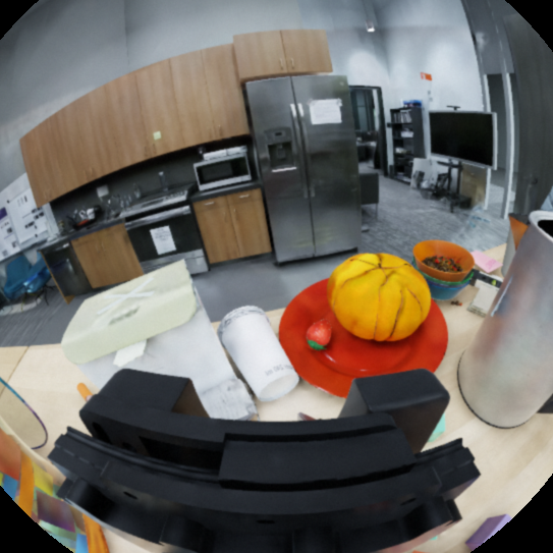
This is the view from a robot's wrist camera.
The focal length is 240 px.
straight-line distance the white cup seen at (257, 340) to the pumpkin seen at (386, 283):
0.173 metres
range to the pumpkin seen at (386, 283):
0.276 metres
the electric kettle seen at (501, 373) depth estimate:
0.158 metres
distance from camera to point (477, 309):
0.313 metres
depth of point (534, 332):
0.122 metres
